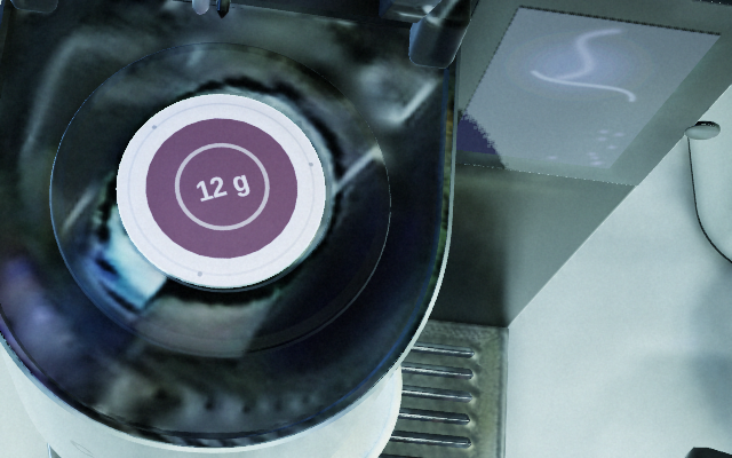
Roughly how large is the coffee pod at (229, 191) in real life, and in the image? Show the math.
Physical size: about 5.1 cm
Endpoints: (116, 191), (324, 191)
Size in pixels = 324 - 116 = 208 px
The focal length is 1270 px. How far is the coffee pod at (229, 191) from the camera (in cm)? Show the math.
Depth = focal length * physical size / size in pixels = 1270 * 5.1 / 208 = 31.1 cm
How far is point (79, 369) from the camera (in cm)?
29.9
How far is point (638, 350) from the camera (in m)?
0.64
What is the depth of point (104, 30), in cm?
33.1
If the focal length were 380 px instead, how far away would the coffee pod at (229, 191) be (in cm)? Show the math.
Depth = focal length * physical size / size in pixels = 380 * 5.1 / 208 = 9.3 cm
